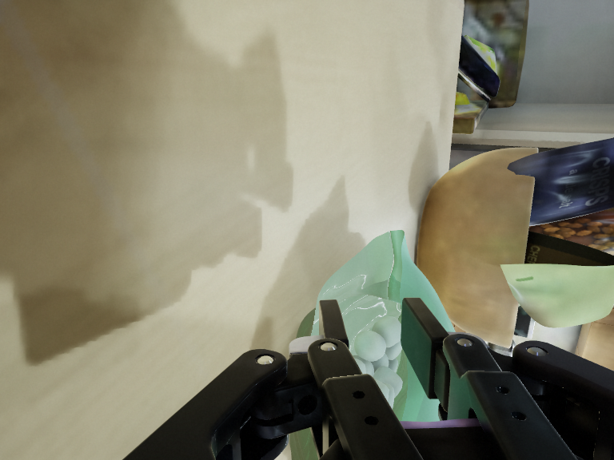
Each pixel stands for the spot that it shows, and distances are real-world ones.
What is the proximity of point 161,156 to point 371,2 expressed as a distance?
22.3 centimetres

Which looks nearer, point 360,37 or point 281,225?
point 281,225

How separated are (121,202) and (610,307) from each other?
0.43m

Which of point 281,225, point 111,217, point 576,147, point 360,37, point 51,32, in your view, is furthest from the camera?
point 576,147

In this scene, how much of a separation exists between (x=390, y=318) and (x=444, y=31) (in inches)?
15.18

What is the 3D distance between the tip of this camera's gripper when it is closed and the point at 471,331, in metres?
0.43

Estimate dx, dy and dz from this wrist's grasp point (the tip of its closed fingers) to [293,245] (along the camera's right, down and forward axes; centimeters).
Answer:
(-3.3, -2.8, 6.6)

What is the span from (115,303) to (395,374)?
268mm

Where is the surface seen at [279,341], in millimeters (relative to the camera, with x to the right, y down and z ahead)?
(-16, 64, 236)

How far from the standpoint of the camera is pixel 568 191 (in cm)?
46.3

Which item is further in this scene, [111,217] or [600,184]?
[600,184]

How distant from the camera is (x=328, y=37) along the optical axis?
0.24 meters

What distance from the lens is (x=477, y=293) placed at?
482 mm

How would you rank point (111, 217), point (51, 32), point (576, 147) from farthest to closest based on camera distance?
point (576, 147)
point (111, 217)
point (51, 32)

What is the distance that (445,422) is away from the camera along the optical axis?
0.09 metres

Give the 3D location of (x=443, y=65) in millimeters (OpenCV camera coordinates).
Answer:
(182, -220, 555)

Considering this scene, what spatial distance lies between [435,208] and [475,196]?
0.06 m

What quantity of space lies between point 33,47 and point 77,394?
96mm

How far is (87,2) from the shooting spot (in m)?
0.11

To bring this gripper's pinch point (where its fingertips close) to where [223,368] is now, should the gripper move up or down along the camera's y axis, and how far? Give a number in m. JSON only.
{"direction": "down", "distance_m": 0.026}

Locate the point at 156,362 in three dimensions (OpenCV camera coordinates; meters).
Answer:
(-0.055, 0.048, 0.151)

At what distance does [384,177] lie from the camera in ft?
1.25

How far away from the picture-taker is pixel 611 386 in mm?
101

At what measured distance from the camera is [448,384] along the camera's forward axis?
12.2 cm

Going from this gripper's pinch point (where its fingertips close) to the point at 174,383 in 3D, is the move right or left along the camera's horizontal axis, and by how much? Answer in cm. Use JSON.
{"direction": "left", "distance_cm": 7.6}

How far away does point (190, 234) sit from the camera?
158mm

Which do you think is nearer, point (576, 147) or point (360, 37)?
point (360, 37)
